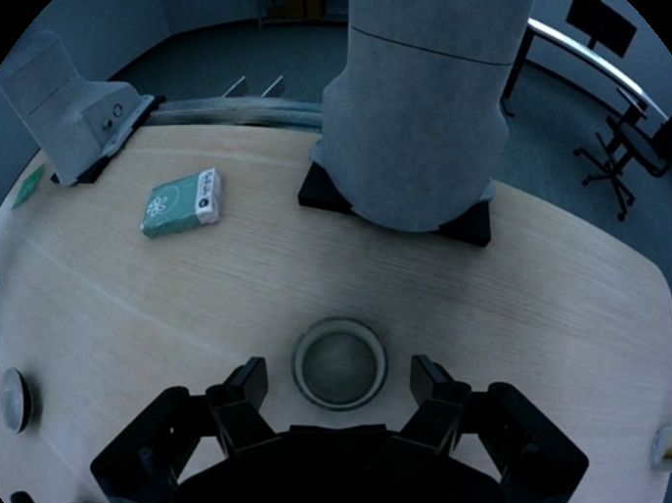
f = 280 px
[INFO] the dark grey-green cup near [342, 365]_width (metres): 0.06
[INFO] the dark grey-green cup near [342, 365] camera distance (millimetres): 182
